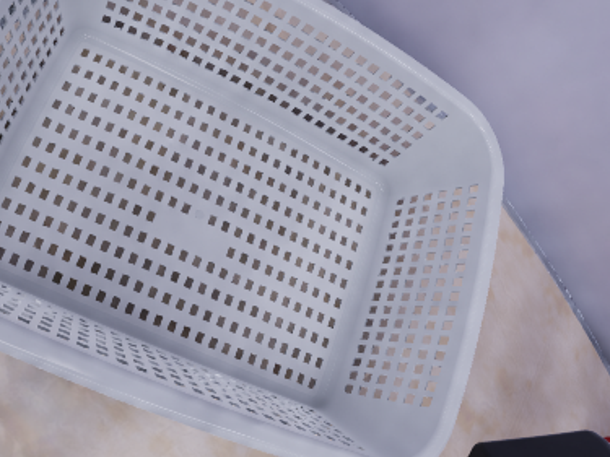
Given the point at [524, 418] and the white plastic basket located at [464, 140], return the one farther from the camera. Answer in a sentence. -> The point at [524, 418] is further away.
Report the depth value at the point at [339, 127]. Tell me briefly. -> Maybe 411 mm.
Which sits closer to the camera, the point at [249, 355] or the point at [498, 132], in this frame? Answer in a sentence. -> I'd say the point at [249, 355].
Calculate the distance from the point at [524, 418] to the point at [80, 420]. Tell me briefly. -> Estimated: 424 mm.
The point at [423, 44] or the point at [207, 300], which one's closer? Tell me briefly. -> Should be the point at [207, 300].
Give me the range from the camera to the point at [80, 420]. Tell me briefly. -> 304 mm from the camera.
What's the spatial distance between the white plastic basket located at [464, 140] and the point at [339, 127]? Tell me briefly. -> Just about 96 mm.
